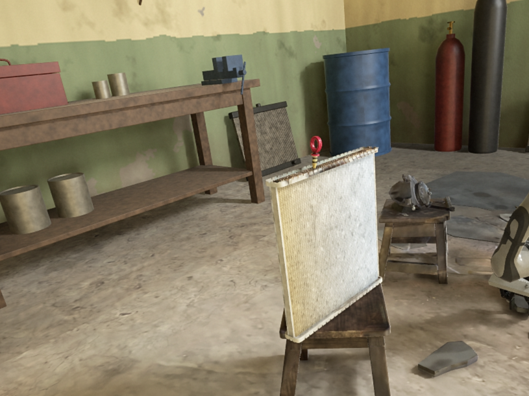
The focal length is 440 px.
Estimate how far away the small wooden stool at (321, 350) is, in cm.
107.2
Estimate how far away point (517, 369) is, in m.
1.228
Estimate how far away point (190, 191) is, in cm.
254.9
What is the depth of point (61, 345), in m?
1.592
